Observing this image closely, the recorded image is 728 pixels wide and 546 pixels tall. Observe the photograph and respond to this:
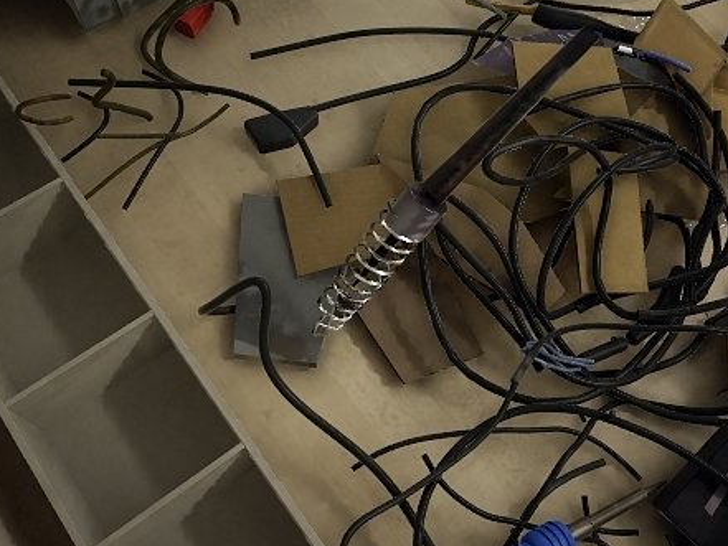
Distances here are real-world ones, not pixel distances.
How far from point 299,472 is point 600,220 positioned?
0.266 m

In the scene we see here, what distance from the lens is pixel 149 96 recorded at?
2.089 feet

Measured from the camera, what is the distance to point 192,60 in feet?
2.139

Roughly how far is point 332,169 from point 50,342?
239 millimetres

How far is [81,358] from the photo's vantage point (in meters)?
0.479

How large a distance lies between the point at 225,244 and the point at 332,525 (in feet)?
0.704

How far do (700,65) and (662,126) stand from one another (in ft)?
0.184

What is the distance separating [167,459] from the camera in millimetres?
522

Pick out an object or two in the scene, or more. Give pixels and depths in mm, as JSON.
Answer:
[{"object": "black power adapter", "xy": [697, 490], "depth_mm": 489}]

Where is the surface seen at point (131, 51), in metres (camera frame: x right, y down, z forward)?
(-0.191, -0.182, 0.653)

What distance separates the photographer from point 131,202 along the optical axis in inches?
22.75

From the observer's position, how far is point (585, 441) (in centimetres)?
53.9

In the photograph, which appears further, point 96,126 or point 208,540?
point 96,126

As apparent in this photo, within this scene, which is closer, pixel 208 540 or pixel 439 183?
pixel 439 183

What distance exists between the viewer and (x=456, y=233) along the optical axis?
563mm

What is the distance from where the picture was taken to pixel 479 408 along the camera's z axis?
1.790 feet

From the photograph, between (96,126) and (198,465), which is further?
(96,126)

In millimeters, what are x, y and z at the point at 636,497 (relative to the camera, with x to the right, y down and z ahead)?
(172, 142, 499)
